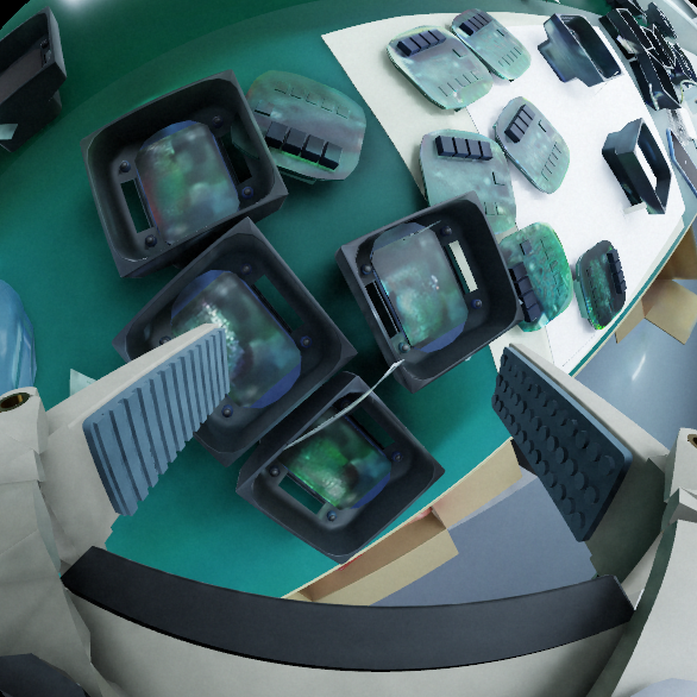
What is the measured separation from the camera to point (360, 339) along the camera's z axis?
0.222m

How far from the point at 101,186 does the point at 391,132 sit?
191 millimetres

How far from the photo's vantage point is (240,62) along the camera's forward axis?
0.568 feet

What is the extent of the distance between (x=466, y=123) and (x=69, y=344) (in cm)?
33.7

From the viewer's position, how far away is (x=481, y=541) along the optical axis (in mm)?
1317

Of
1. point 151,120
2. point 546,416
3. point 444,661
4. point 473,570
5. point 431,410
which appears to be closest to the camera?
point 444,661

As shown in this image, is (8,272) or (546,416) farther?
(8,272)

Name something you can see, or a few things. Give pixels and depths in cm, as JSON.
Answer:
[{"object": "green circuit board", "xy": [603, 283], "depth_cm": 26.3}, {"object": "black housing", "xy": [253, 339], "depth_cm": 18.3}]

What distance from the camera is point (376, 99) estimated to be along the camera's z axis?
20.1 cm

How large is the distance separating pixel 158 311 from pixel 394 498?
0.598 feet

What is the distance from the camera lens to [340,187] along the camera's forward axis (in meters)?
0.206

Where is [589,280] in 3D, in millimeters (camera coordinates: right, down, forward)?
(226, -67, 256)

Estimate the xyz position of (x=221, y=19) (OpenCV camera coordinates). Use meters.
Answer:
(-0.102, -0.259, 0.161)

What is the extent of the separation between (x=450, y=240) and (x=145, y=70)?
0.258m

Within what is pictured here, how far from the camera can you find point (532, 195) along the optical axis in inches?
9.55

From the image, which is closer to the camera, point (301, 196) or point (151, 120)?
point (151, 120)

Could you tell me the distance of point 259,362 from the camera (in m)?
0.185

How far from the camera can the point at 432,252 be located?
0.668 feet
